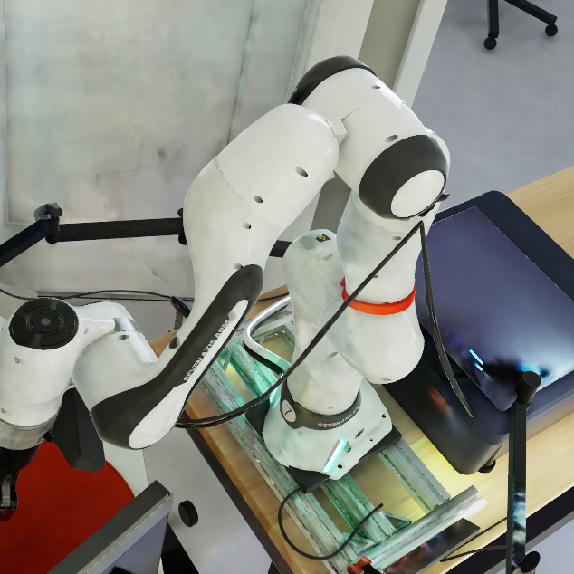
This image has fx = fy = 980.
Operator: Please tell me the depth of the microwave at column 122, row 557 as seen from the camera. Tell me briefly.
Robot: Roughly 1.24 metres.
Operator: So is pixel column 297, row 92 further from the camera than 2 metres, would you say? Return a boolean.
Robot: False
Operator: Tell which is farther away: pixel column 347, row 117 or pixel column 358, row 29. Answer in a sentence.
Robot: Pixel column 358, row 29 sits farther back.
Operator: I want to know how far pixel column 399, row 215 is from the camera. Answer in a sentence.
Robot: It's roughly 1.07 metres from the lens.
